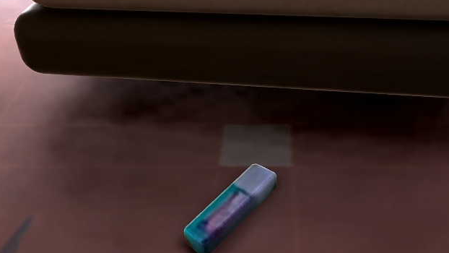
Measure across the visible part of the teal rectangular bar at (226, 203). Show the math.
Real size ~ 2.9 cm
Endpoints: (218, 195), (242, 220)
Size in pixels = sqrt((242 - 218)**2 + (220 - 195)**2) = 35 px
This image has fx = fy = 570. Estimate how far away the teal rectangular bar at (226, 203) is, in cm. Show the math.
Depth = focal length * real size / size in pixels = 570 * 2.9 / 35 = 47.2 cm
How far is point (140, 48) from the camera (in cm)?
53.5
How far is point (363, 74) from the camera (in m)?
0.50
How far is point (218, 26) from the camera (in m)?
0.52
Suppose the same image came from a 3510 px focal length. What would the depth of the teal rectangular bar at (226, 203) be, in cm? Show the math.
Depth = focal length * real size / size in pixels = 3510 * 2.9 / 35 = 290.8 cm
